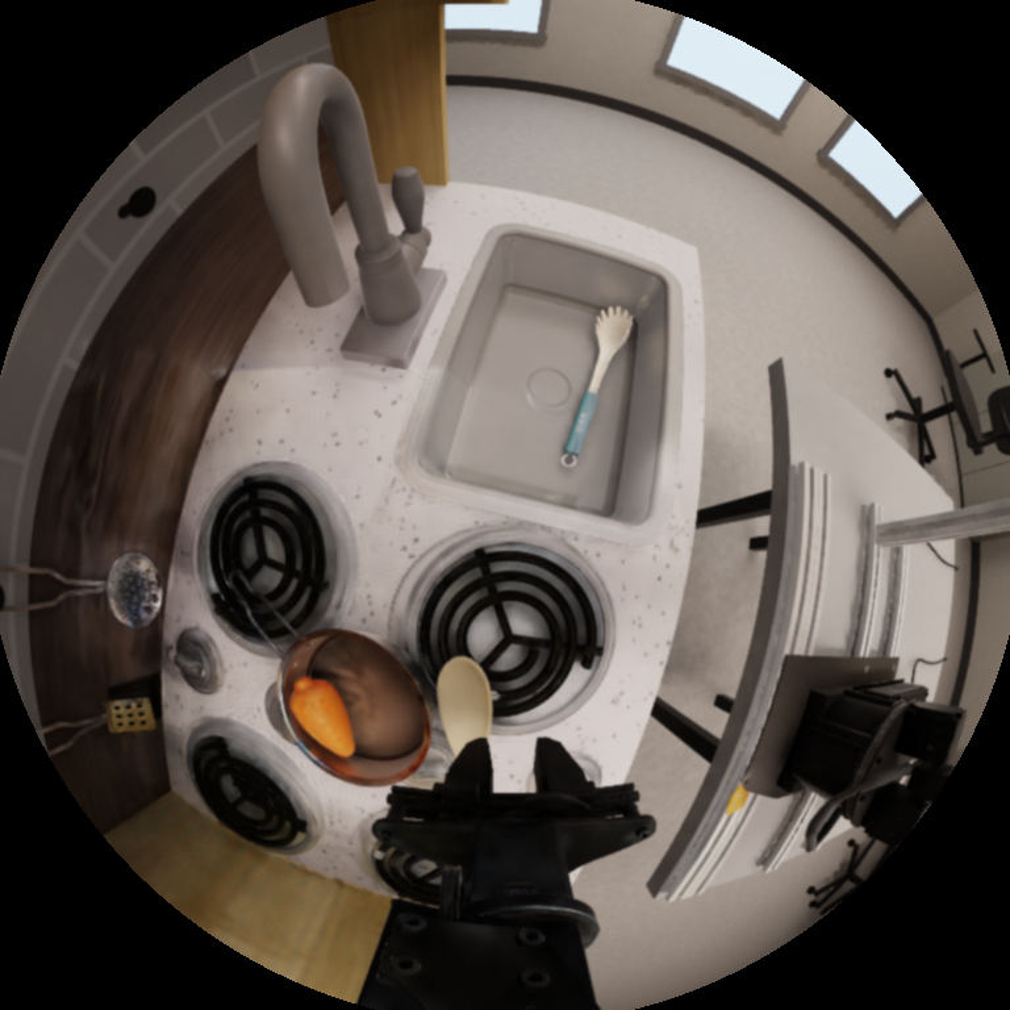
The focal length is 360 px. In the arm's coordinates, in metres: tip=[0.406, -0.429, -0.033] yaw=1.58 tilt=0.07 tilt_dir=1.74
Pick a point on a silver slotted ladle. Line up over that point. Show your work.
Silver slotted ladle: at (157, 584)
Where the gripper would land: (506, 719)
Offset right in the picture ≈ -0.253 m
Offset up in the picture ≈ 0.069 m
Picture right, in the arm's axes = (cos(yaw), sin(yaw)) = (cos(1.58), sin(1.58)) = (-0.009, 1.000)
Picture up, in the arm's axes = (-sin(yaw), cos(yaw)) = (-1.000, -0.009)
Move = offset right * picture right + offset up * picture up = -0.253 * (-0.009, 1.000) + 0.069 * (-1.000, -0.009) = (-0.067, -0.254) m
New position = tip + move = (0.406, -0.429) + (-0.067, -0.254) = (0.339, -0.683) m
Distance to move = sqrt((-0.067)^2 + (-0.254)^2) = 0.263 m
Lined up before moving (within 0.02 m)? 0.263 >= 0.02, so no
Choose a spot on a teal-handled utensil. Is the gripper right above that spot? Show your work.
Teal-handled utensil: at (617, 336)
Where the gripper would land: (506, 719)
Offset right in the picture ≈ 0.119 m
Offset up in the picture ≈ 0.318 m
Picture right, in the arm's axes = (cos(yaw), sin(yaw)) = (cos(1.58), sin(1.58)) = (-0.009, 1.000)
Picture up, in the arm's axes = (-sin(yaw), cos(yaw)) = (-1.000, -0.009)
Move = offset right * picture right + offset up * picture up = 0.119 * (-0.009, 1.000) + 0.318 * (-1.000, -0.009) = (-0.319, 0.116) m
New position = tip + move = (0.406, -0.429) + (-0.319, 0.116) = (0.087, -0.313) m
Distance to move = sqrt((-0.319)^2 + 0.116^2) = 0.339 m
Lined up (within 0.02 m)? 0.339 >= 0.02, so no
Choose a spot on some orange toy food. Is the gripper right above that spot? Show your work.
Orange toy food: at (333, 725)
Where the gripper would land: (506, 719)
Offset right in the picture ≈ -0.100 m
Offset up in the picture ≈ 0.002 m
Picture right, in the arm's axes = (cos(yaw), sin(yaw)) = (cos(1.58), sin(1.58)) = (-0.009, 1.000)
Picture up, in the arm's axes = (-sin(yaw), cos(yaw)) = (-1.000, -0.009)
Move = offset right * picture right + offset up * picture up = -0.100 * (-0.009, 1.000) + 0.002 * (-1.000, -0.009) = (-0.001, -0.100) m
New position = tip + move = (0.406, -0.429) + (-0.001, -0.100) = (0.405, -0.529) m
Distance to move = sqrt((-0.001)^2 + (-0.100)^2) = 0.100 m
Lined up (within 0.02 m)? 0.100 >= 0.02, so no
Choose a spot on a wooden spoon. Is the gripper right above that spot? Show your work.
Wooden spoon: at (458, 696)
Where the gripper would land: (506, 719)
Offset right in the picture ≈ -0.028 m
Offset up in the picture ≈ 0.021 m
Picture right, in the arm's axes = (cos(yaw), sin(yaw)) = (cos(1.58), sin(1.58)) = (-0.009, 1.000)
Picture up, in the arm's axes = (-sin(yaw), cos(yaw)) = (-1.000, -0.009)
Move = offset right * picture right + offset up * picture up = -0.028 * (-0.009, 1.000) + 0.021 * (-1.000, -0.009) = (-0.021, -0.028) m
New position = tip + move = (0.406, -0.429) + (-0.021, -0.028) = (0.385, -0.457) m
Distance to move = sqrt((-0.021)^2 + (-0.028)^2) = 0.035 m
Lined up (within 0.02 m)? 0.035 >= 0.02, so no
